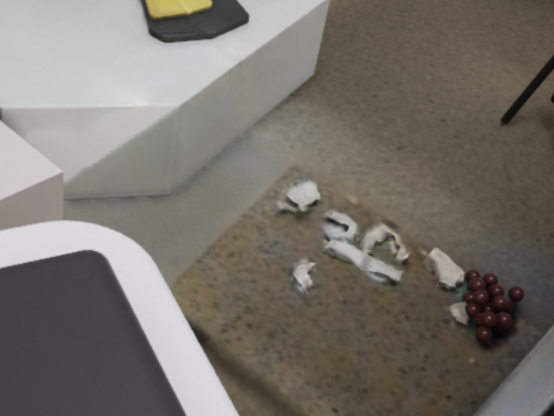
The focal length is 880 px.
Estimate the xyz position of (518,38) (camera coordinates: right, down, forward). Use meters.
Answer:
(0.533, -0.373, 1.948)

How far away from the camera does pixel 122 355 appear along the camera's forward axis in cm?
29.6

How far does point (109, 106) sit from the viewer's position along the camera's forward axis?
121.6 centimetres

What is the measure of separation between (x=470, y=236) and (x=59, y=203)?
0.660 metres

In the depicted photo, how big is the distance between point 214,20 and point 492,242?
1.852 feet

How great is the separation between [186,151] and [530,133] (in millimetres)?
696

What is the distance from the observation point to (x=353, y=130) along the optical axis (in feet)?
5.139

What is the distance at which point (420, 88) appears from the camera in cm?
171.7

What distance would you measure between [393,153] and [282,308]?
44.3 centimetres

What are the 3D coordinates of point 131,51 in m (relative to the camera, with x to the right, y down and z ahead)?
(-0.218, -0.235, 1.331)

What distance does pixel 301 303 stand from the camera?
1.220 metres

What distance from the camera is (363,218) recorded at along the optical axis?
138.4 cm

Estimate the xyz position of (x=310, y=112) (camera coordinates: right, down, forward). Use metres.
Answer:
(0.060, -0.172, 1.590)

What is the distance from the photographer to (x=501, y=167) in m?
1.553

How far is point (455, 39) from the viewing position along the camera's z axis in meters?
1.895

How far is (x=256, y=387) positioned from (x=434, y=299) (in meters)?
0.321

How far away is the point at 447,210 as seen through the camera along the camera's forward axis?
4.705 ft
